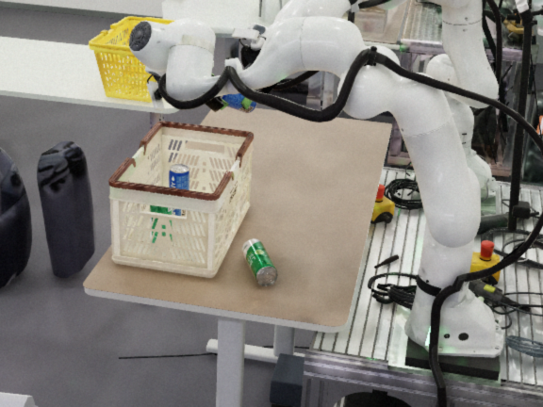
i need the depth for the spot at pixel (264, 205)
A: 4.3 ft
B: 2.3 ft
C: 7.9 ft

C

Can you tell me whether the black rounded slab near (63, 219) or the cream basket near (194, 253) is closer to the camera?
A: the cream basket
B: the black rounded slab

A

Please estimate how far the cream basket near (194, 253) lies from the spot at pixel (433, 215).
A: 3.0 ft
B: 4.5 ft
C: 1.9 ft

C

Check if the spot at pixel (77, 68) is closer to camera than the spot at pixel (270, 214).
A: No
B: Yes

A

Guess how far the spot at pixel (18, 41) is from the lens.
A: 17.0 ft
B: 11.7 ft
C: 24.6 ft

B

